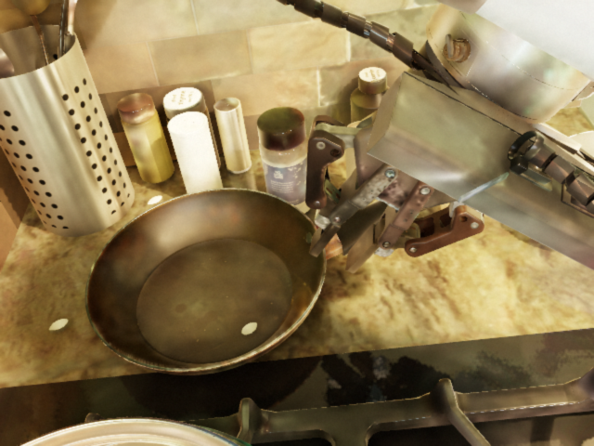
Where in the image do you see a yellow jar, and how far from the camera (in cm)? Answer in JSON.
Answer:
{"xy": [153, 165], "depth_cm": 62.3}

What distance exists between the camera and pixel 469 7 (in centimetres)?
18.6

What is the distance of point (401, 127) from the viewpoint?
0.809ft

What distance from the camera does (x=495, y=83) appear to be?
11.21 inches

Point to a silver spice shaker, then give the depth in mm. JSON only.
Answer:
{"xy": [228, 111], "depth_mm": 586}

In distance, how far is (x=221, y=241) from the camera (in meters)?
0.558

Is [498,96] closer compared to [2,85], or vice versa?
[498,96]

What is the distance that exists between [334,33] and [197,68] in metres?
0.144

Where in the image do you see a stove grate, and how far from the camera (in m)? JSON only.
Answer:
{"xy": [465, 409], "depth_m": 0.385}

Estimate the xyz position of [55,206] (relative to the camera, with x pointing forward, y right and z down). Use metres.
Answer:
(0.561, -0.234, -0.016)

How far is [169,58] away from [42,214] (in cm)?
20.1

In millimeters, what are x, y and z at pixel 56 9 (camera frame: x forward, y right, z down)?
(543, -225, -199)

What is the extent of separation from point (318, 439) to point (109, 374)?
178mm

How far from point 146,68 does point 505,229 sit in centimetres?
38.7

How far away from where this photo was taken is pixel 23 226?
61.0 centimetres

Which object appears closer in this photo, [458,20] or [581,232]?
[581,232]

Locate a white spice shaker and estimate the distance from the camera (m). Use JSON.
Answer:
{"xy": [204, 173], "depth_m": 0.578}

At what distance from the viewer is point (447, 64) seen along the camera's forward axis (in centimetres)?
29.6

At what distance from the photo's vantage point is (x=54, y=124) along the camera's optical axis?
50.5 cm

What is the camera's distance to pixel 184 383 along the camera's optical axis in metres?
0.449

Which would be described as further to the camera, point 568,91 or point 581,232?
point 568,91
